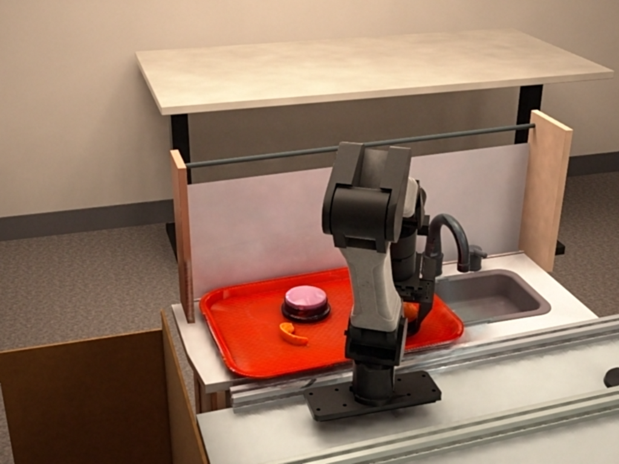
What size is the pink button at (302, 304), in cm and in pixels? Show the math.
Actual size ≈ 8.5 cm
Edges: (281, 304), (329, 304)
Apparent size = 329 - 281 = 48 px
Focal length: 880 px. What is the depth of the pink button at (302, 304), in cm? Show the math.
Distance = focal length × actual size / apparent size = 880 × 8.5 / 48 = 155.8 cm
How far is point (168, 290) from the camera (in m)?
3.16
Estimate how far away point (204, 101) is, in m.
2.74
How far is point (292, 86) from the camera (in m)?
2.90
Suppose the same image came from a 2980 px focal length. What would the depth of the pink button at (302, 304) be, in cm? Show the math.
Distance = focal length × actual size / apparent size = 2980 × 8.5 / 48 = 527.7 cm
